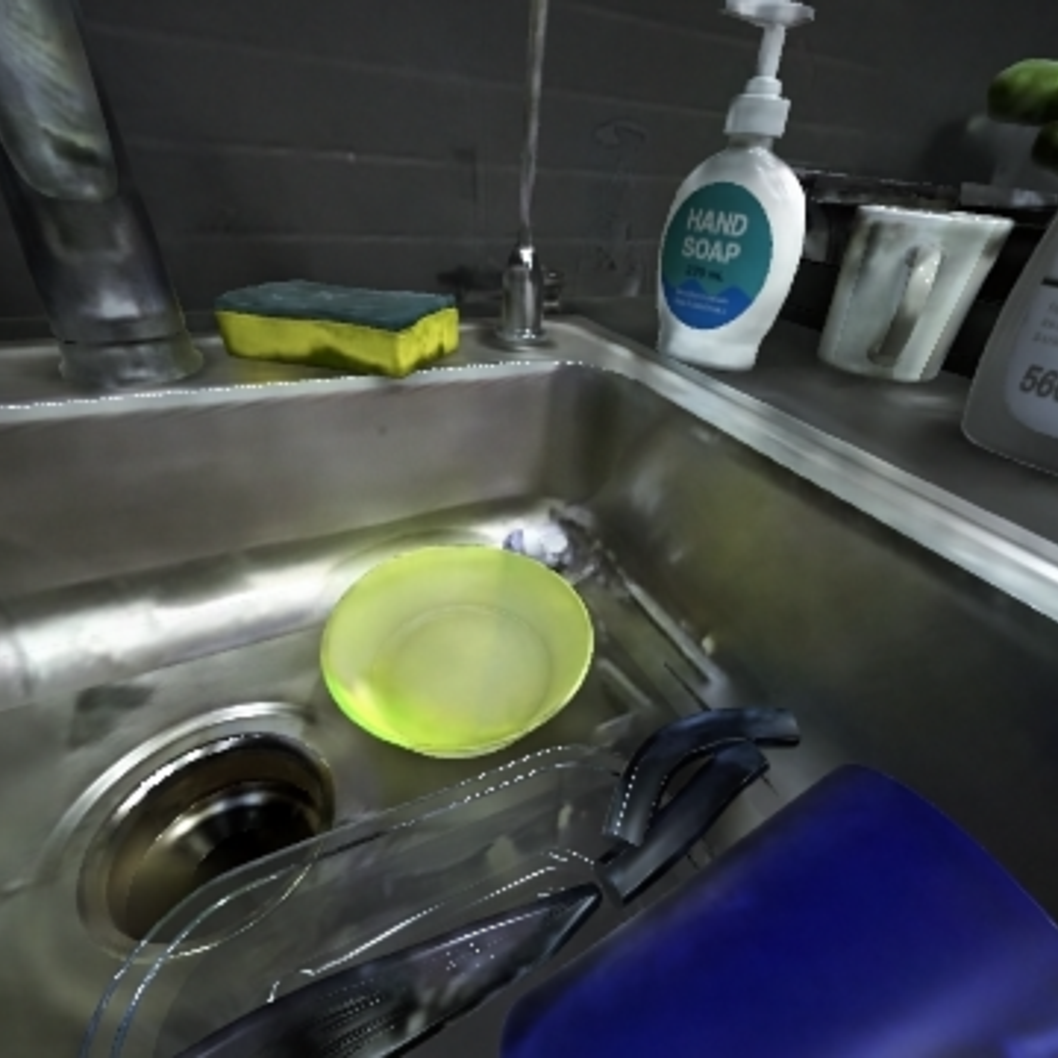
Which lies at the greater depth: the yellow green bowl at pixel (486,633) or the dark utensil at pixel (404,983)?
yellow green bowl
Tell me how wide the yellow green bowl at pixel (486,633) is. Use metres.
0.123
What's farther from the viewpoint: the white hand soap bottle at pixel (745,245) or the tap spout at pixel (27,45)?
white hand soap bottle
From the camera, how far is the white mug at pixel (903,271)? Use metres.
0.308
